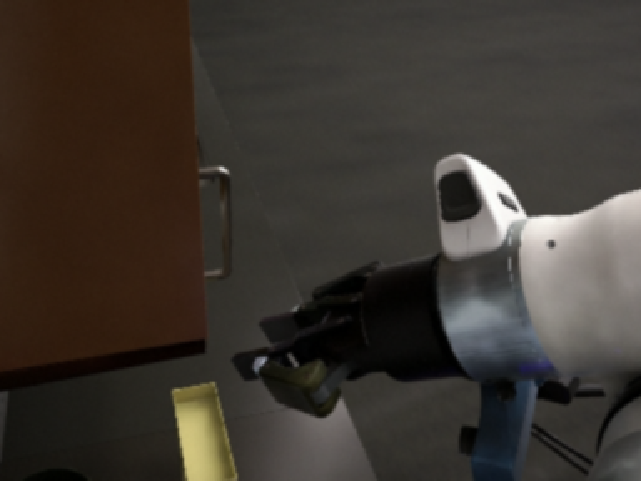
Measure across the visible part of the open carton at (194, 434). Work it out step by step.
True size ~ 6.7 cm
Edges: (177, 437), (225, 431)
Size in pixels = sqrt((225 - 177)**2 + (437 - 431)**2) = 48 px
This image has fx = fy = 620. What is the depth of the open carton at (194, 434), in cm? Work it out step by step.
Depth = focal length * true size / size in pixels = 620 * 6.7 / 48 = 86.5 cm
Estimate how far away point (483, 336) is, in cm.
32.1
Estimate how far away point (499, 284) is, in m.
0.314
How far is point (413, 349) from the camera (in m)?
0.355
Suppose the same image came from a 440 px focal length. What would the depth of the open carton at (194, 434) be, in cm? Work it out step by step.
Depth = focal length * true size / size in pixels = 440 * 6.7 / 48 = 61.4 cm
